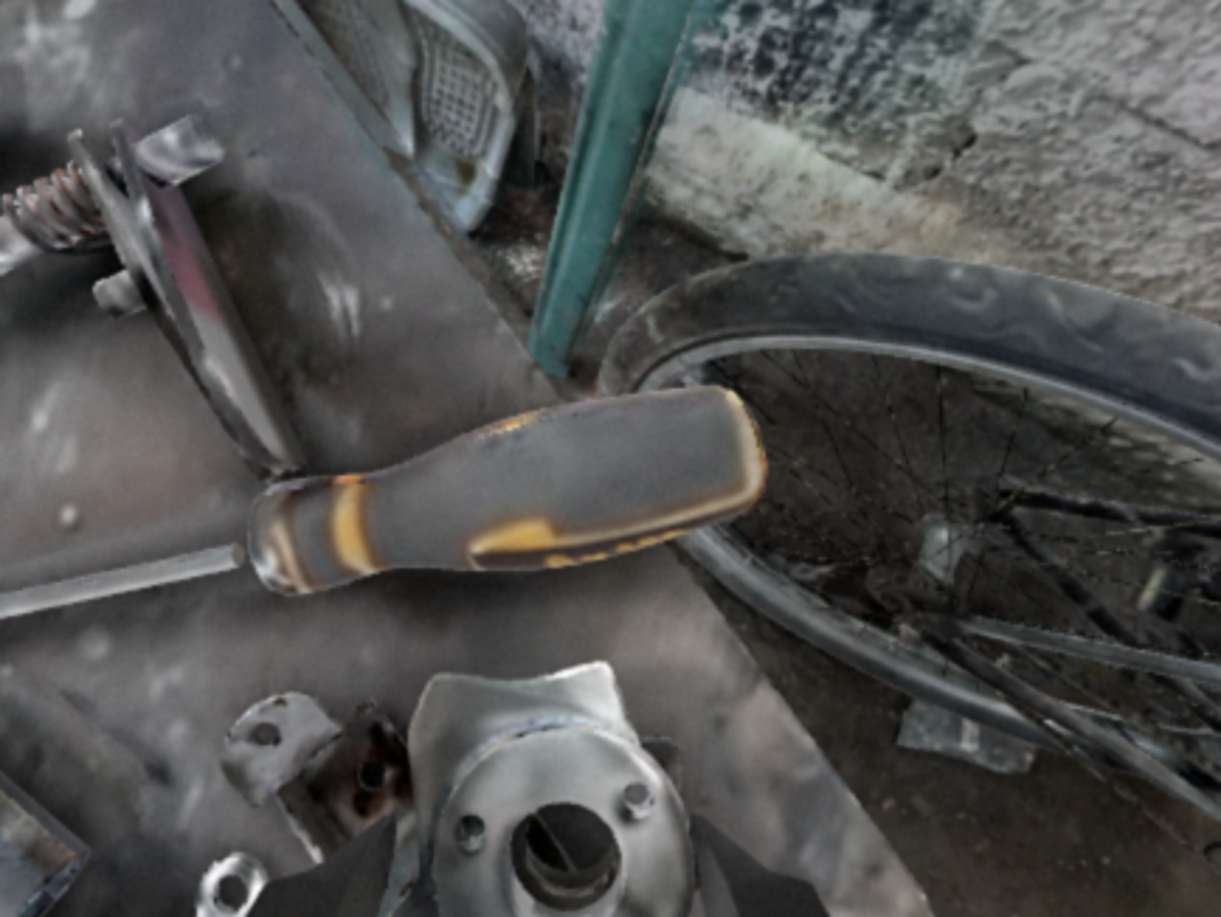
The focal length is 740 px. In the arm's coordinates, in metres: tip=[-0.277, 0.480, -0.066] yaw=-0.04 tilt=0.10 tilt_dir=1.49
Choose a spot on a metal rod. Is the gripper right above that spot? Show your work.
Metal rod: pixel (170, 246)
Going straight down, the gripper lands at: (541, 765)
Offset right in the picture ≈ -0.083 m
Offset up in the picture ≈ 0.118 m
Picture right, in the arm's axes = (cos(yaw), sin(yaw)) = (cos(-0.04), sin(-0.04)) = (0.999, -0.040)
Picture up, in the arm's axes = (-sin(yaw), cos(yaw)) = (0.040, 0.999)
Move = offset right × picture right + offset up × picture up = -0.083 × (0.999, -0.040) + 0.118 × (0.040, 0.999) = (-0.078, 0.121) m
Target = tip + move = (-0.277, 0.480) + (-0.078, 0.121) = (-0.355, 0.601) m
Length of the move = √((-0.078)² + 0.121²) = 0.144 m
Lined up (within 0.02 m)? 0.144 ≥ 0.02, so no
